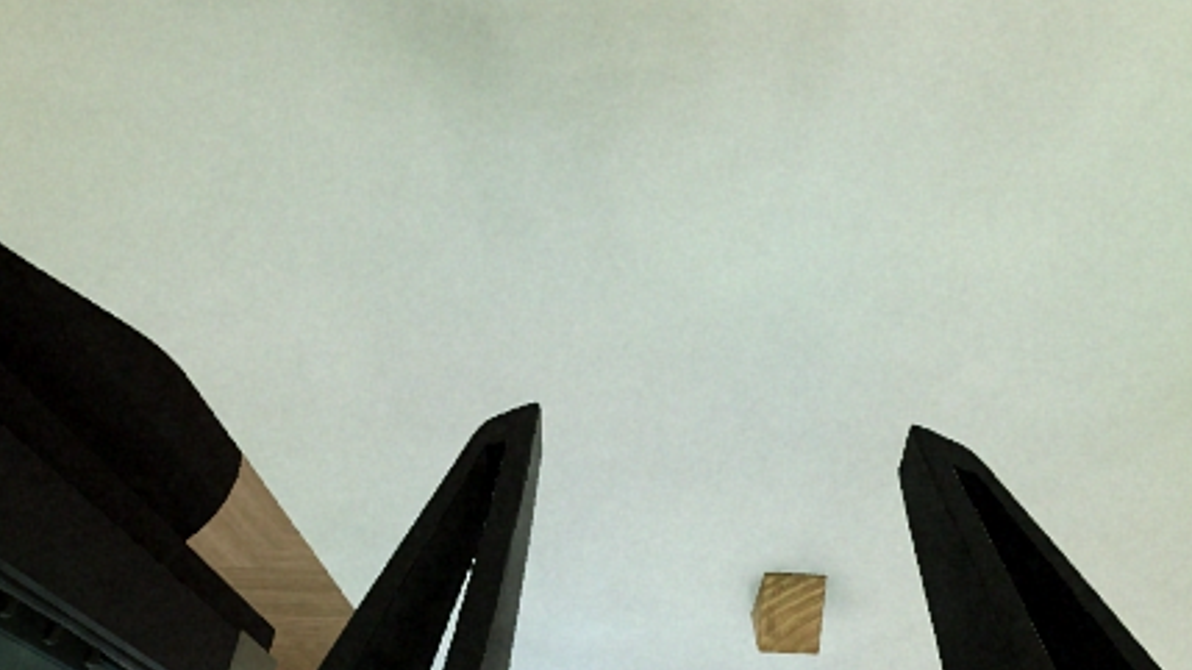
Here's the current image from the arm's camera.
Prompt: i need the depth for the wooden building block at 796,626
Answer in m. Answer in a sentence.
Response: The distance between the lens and the wooden building block at 796,626 is 0.354 metres.

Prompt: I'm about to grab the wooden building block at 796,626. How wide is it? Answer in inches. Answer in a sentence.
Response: For the wooden building block at 796,626, the width is 1.1 inches.

